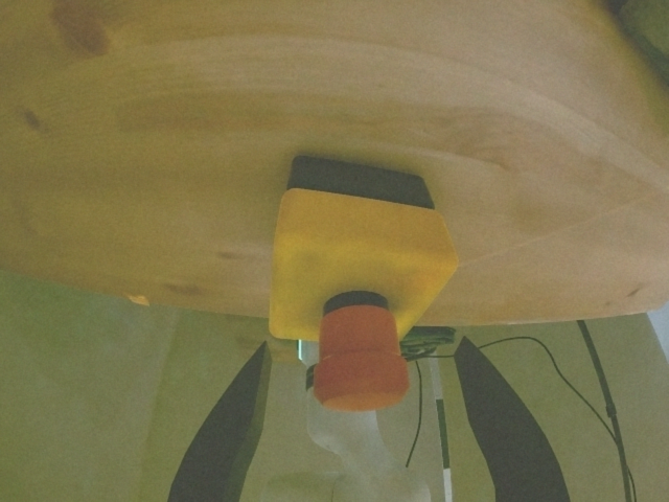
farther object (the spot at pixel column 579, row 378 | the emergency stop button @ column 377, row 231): spot at pixel column 579, row 378
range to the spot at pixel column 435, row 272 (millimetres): 111
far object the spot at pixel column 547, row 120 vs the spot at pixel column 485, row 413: spot at pixel column 547, row 120
